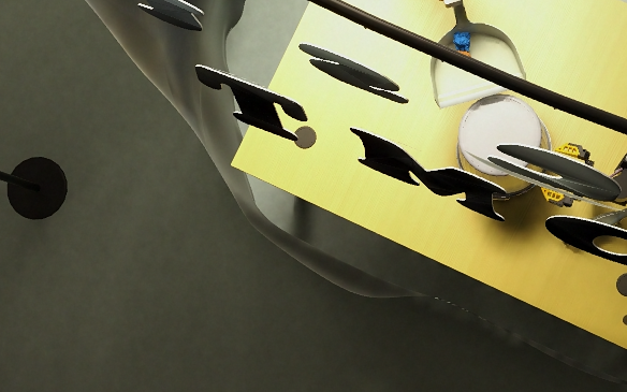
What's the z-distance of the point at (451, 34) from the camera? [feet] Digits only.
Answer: 11.6
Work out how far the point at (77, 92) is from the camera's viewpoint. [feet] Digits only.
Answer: 15.7
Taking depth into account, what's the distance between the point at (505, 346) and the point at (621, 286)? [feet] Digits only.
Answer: 2.7
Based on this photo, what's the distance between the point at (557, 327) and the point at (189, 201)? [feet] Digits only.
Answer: 3.9
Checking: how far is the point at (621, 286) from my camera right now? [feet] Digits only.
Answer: 12.2
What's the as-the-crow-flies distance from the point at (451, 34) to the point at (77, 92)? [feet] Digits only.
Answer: 5.5
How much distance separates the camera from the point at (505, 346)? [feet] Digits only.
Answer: 14.7
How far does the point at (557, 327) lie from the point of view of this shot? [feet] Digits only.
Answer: 14.6
